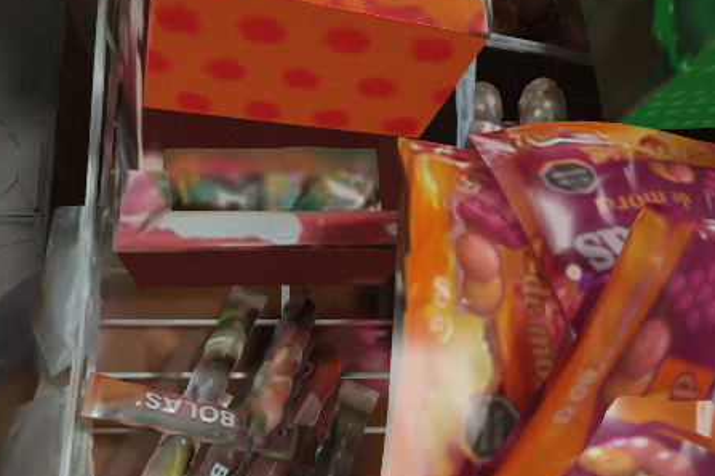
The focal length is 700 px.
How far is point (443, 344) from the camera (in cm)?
21.0
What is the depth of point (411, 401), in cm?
20.7
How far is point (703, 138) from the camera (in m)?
0.344
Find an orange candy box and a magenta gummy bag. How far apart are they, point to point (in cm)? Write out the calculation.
Orange candy box: at (221, 7), depth: about 23.4 cm
Magenta gummy bag: at (669, 328), depth: about 18.9 cm
Difference across the image: about 16.4 cm
Depth difference = 23.4 - 18.9 = 4.5 cm
Straight-line distance = sqrt(difference across the image^2 + depth difference^2) = sqrt(16.4^2 + 4.5^2) = 17.0 cm
